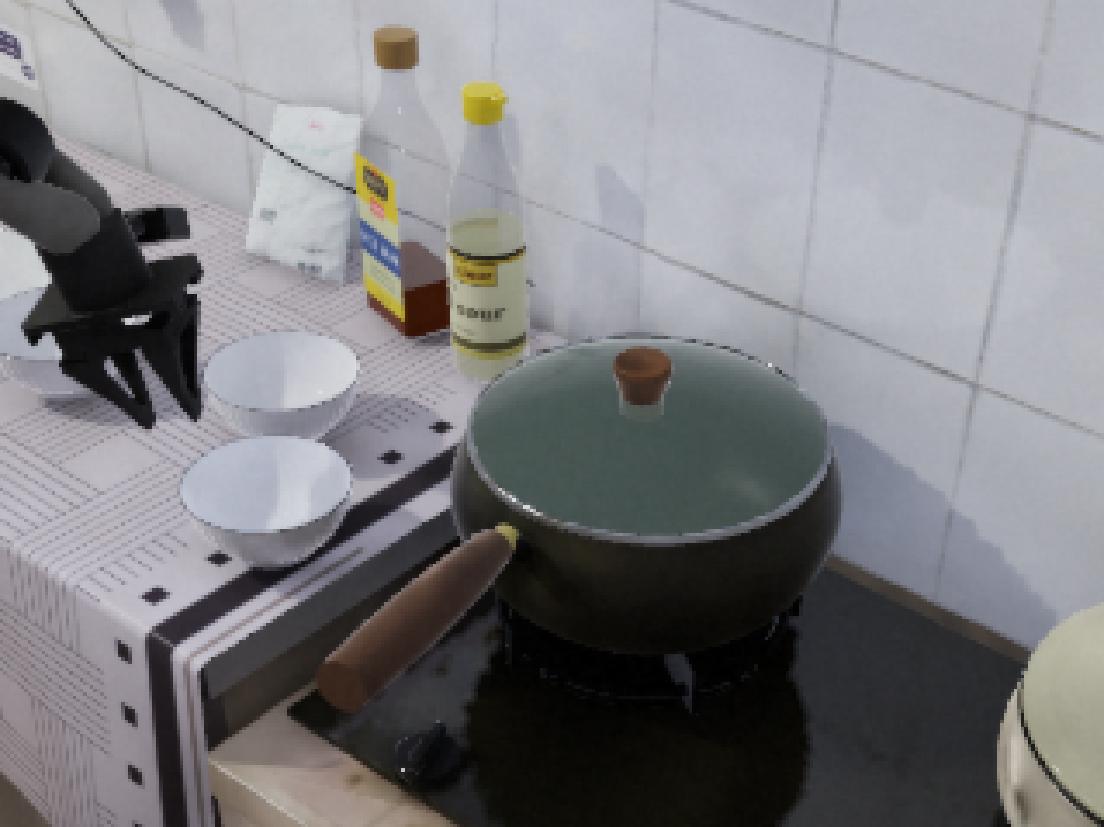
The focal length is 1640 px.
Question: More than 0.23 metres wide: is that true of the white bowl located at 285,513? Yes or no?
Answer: No

